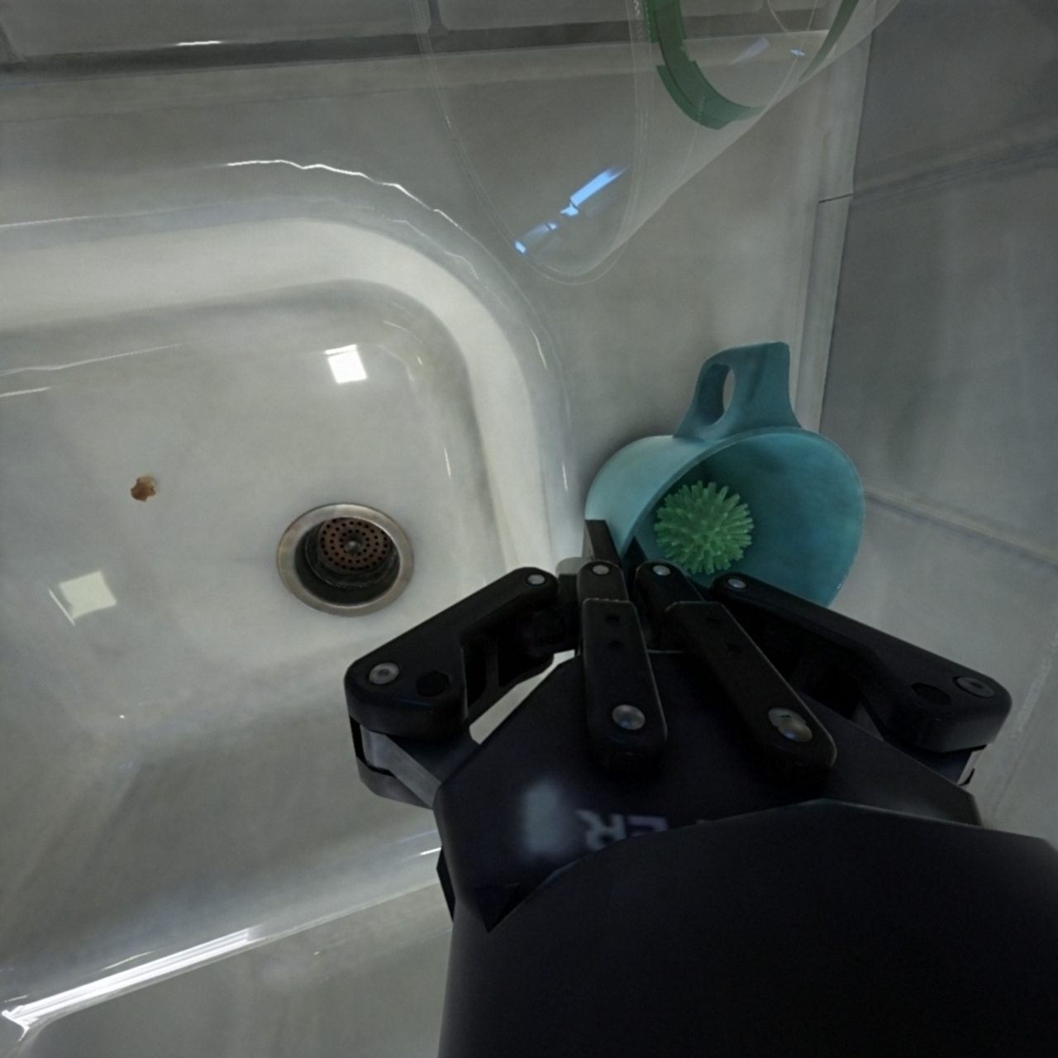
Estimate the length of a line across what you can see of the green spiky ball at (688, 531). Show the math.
Actual span ≈ 4.1 cm
Edge pixels: (656, 540), (745, 516)
Span in the image = √((745 − 656)² + (540 − 516)²) = 92 px
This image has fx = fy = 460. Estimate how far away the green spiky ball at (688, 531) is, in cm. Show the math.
Distance from the camera = focal length × actual span ÷ span in the image = 460 × 4.1 ÷ 92 = 20.5 cm
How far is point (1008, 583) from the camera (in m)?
0.15
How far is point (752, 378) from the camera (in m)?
0.13
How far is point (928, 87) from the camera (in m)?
0.14
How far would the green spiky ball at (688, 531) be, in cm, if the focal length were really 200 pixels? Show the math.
Distance from the camera = focal length × actual span ÷ span in the image = 200 × 4.1 ÷ 92 = 8.9 cm
